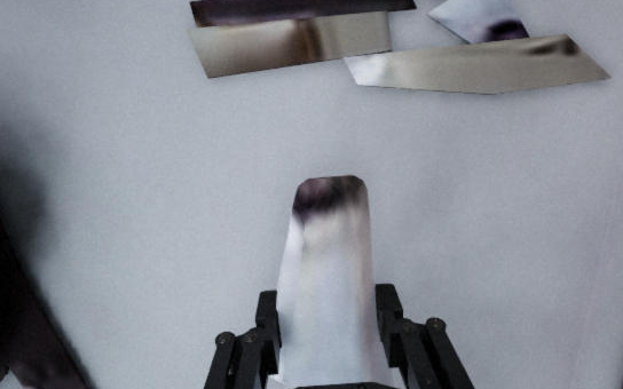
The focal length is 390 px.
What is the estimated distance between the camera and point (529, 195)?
0.635ft

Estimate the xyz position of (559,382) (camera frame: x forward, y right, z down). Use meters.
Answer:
(0.206, 0.129, 0.098)

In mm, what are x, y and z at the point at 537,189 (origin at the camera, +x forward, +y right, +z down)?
(193, 112, -3)

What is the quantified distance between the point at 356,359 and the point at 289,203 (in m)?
0.077

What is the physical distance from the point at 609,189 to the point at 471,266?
77 millimetres

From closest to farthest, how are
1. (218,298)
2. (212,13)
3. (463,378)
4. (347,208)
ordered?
(463,378) → (347,208) → (212,13) → (218,298)

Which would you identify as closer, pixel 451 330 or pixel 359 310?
pixel 359 310

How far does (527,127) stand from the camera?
18.9 centimetres

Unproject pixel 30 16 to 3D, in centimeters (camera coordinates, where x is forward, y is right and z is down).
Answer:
(18.3, -13.3, -8.4)

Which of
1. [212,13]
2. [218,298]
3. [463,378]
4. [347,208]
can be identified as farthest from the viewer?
[218,298]

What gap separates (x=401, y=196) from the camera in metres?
0.194

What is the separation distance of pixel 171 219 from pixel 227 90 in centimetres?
6.9

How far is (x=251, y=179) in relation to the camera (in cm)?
19.3

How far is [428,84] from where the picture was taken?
18.4cm

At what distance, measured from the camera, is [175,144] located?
7.51 inches

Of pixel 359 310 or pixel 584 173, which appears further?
pixel 584 173

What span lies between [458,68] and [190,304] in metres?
0.176

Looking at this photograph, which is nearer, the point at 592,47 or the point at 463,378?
the point at 463,378

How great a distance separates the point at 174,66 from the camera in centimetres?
18.6

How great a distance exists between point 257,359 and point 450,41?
0.533 feet

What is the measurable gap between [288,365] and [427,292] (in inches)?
3.13

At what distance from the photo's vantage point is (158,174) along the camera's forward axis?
193mm

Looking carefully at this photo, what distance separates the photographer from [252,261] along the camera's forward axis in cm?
19.8
